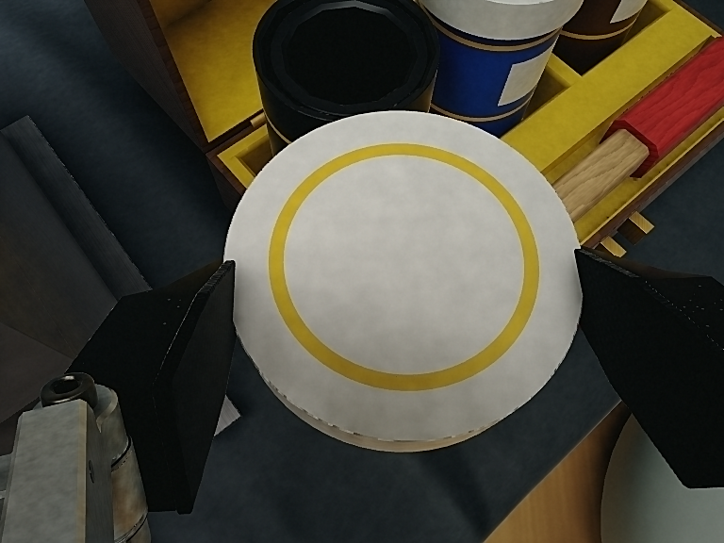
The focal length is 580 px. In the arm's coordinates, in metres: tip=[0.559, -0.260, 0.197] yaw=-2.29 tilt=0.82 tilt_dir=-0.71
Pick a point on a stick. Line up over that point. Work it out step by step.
Stick: at (671, 117)
Going straight down, the gripper lands at: (378, 377)
Gap right in the image ≈ 0.137 m
Gap up in the image ≈ 0.104 m
Image right, in the arm's axes = (cos(yaw), sin(yaw)) = (cos(-2.29), sin(-2.29)) = (-0.659, -0.752)
Image up, in the arm's axes = (-sin(yaw), cos(yaw)) = (0.752, -0.659)
Move = gap right × image right + gap up × image up = 0.137 × (-0.659, -0.752) + 0.104 × (0.752, -0.659) = (-0.012, -0.172) m
New position = tip + move = (0.559, -0.260) + (-0.012, -0.172) = (0.547, -0.432) m
Distance to move = √((-0.012)² + (-0.172)²) = 0.172 m
Lined up before the move (within 0.02 m)? 0.172 ≥ 0.02, so no
